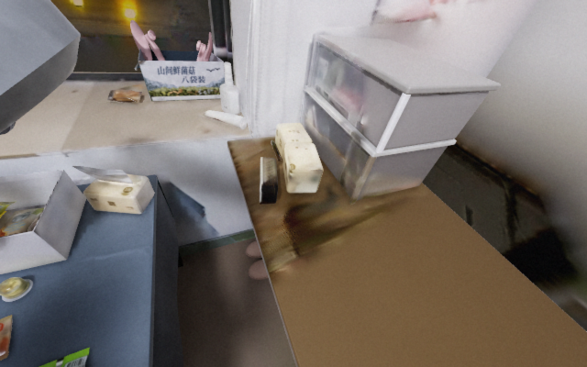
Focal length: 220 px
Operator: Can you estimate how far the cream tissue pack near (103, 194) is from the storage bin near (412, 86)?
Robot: 31.6 inches
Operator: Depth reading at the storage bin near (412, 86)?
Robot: 16.4 inches
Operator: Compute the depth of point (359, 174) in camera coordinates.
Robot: 23.7 inches
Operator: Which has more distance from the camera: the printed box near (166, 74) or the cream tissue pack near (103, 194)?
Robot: the printed box
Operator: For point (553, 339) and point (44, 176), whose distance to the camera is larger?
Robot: point (44, 176)
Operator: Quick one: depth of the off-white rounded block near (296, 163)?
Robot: 23.8 inches
